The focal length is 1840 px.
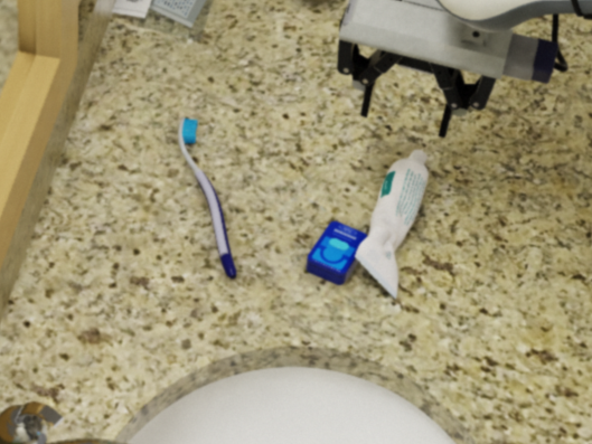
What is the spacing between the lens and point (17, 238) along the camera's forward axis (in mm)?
1572

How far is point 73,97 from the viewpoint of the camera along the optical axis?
1.72 metres

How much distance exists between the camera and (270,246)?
165.9 cm

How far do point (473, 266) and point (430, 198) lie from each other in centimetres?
9.0

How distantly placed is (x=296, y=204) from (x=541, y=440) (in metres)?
0.33

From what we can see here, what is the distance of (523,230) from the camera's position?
1.70 metres

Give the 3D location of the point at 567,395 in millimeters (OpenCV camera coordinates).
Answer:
(233, 149, 1573)

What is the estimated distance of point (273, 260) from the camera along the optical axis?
5.407ft

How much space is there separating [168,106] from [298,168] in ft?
0.47

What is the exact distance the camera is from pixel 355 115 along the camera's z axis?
1788 mm

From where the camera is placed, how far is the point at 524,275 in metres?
1.66

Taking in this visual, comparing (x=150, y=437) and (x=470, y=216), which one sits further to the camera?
(x=470, y=216)

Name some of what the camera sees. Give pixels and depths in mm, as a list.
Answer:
- blue dental floss box [329,265]: 1624 mm

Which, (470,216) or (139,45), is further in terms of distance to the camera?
(139,45)

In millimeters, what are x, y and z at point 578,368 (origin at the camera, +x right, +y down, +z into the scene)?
(245, 127, 1595)

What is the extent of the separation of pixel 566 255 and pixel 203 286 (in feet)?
1.11

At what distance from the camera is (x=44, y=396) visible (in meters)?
1.52

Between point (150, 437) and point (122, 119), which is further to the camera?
point (122, 119)
